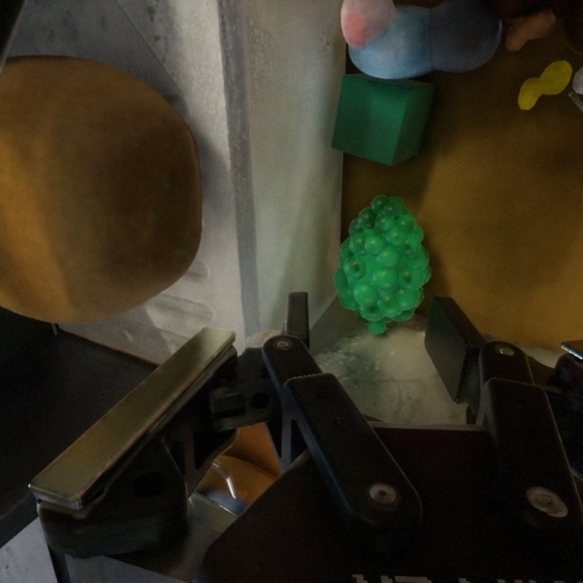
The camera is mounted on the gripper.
Prompt: Looking at this photo, what's the depth of the green toy grapes located at (368, 282)? Give it in cm. Just the number.
Response: 19.8

Prompt: depth of the point at (382, 400)
Give it in cm. Just the number.
Response: 18.1

Prompt: How far into the scene is the green block located at (398, 106), counting from the camera? Give it in cm. Just the number.
Response: 17.1

Prompt: Does the blue plush toy located at (438, 35) lie farther from the camera than the point at (263, 427)?
Response: no

